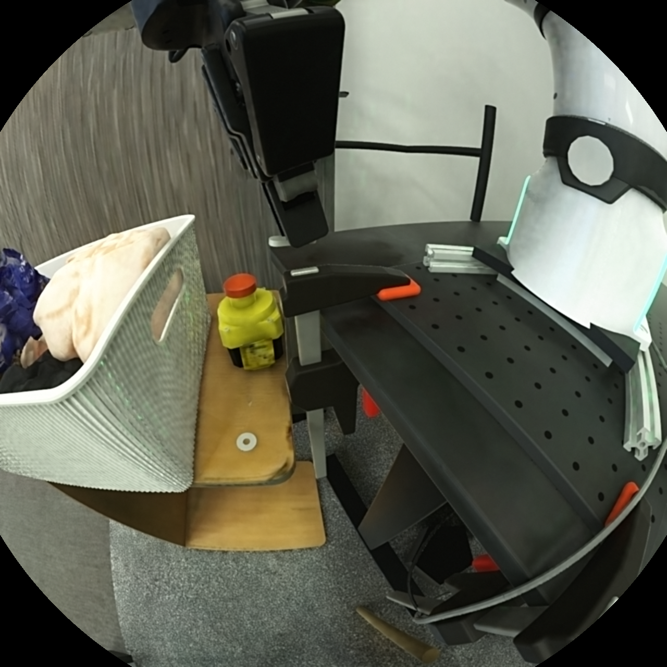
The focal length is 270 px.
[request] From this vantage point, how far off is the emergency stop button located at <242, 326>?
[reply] about 261 millimeters
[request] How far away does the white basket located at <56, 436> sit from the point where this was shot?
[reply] about 92 millimeters
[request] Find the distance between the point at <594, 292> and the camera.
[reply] about 120 millimeters
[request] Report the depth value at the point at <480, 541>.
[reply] about 87 millimeters
